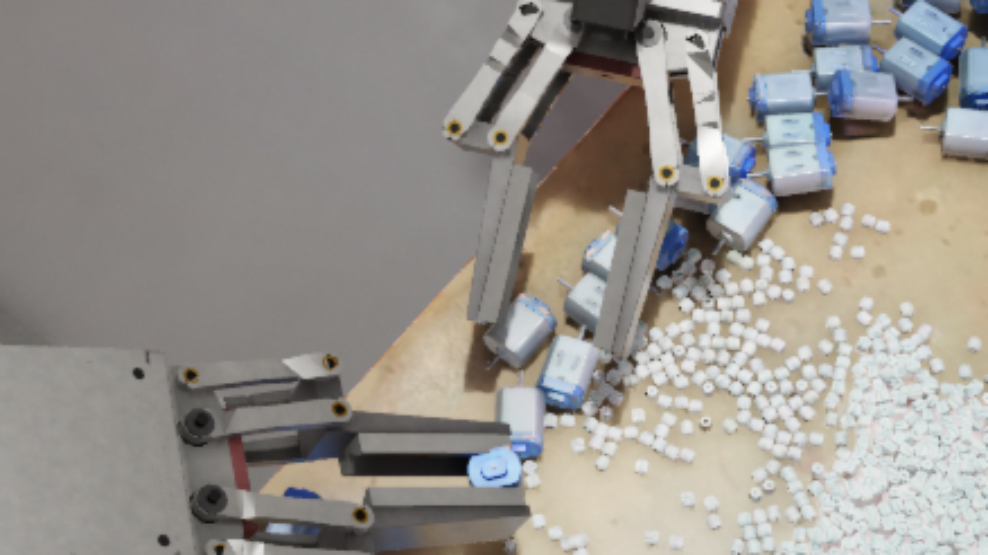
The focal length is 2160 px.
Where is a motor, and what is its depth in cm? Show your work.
Pixel: (533, 316)
Opposite edges: (485, 369), (544, 304)
Size in pixels = √((544 - 485)² + (369 - 304)²) = 88 px
Actual size ≈ 3.5 cm
Distance from the camera = focal length × actual size / size in pixels = 2160 × 3.5 / 88 = 85.9 cm
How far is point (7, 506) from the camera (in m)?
0.680
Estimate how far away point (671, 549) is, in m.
0.824
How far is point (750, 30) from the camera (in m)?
0.941
